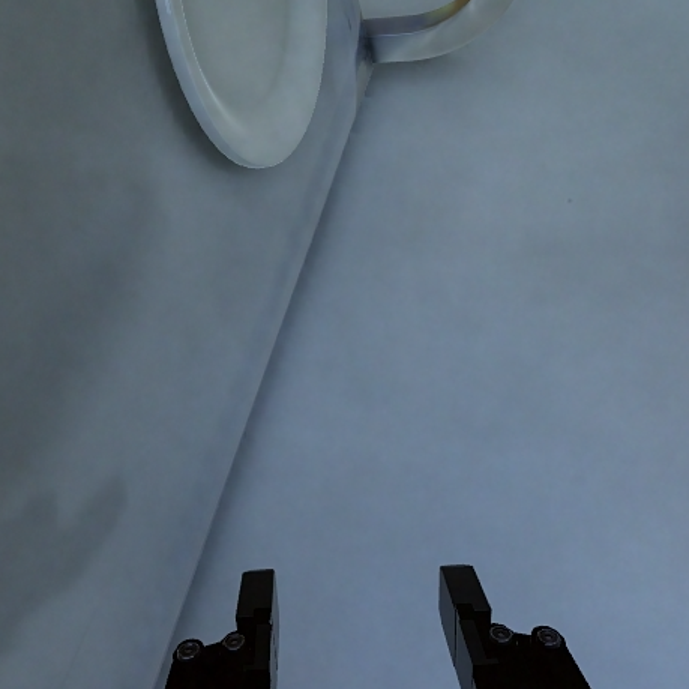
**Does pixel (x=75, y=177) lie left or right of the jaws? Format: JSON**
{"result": "left"}

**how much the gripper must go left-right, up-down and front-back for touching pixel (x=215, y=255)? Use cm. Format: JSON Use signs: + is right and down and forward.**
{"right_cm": -6.6, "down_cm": -3.3, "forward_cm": 27.7}

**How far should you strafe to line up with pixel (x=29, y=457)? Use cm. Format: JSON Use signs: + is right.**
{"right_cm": -13.2}

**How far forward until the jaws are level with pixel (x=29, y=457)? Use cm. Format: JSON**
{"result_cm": 12.1}

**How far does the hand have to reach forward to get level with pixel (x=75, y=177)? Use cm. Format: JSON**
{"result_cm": 17.2}

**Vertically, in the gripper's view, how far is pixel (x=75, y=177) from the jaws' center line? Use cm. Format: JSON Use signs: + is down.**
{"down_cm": -8.8}

